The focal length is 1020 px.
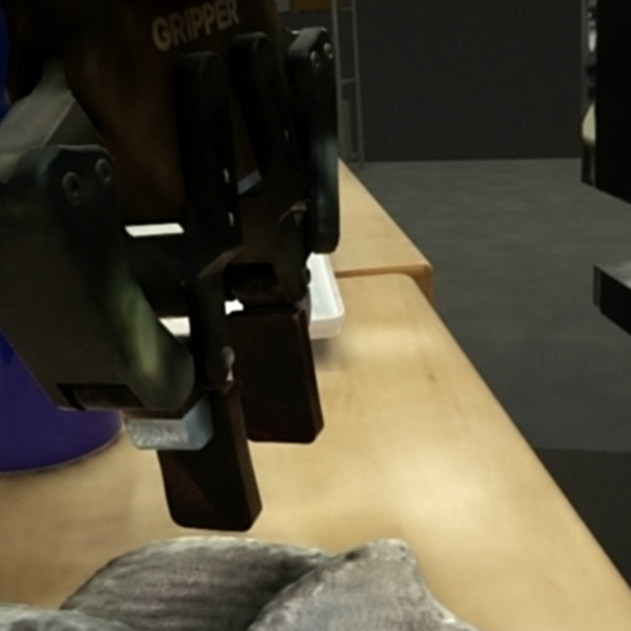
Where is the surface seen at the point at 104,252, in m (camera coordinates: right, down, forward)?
(-0.036, -0.011, 0.176)

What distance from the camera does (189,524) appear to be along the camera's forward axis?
24.1cm

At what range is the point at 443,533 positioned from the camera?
0.912 ft

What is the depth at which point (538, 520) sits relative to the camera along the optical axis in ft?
0.92

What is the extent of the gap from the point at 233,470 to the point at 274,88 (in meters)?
0.09

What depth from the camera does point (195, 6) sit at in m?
0.21

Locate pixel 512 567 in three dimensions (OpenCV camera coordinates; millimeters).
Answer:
(51, 65, 258)

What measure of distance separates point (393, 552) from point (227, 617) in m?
0.05

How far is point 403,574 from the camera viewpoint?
0.25 metres

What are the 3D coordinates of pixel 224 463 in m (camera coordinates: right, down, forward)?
(-0.020, 0.033, 0.229)

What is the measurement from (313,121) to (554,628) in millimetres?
139

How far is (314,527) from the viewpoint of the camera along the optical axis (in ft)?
0.94

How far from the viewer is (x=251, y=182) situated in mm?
233

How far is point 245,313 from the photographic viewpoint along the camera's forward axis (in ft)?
0.86

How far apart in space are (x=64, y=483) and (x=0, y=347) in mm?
48

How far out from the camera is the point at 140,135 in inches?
7.57
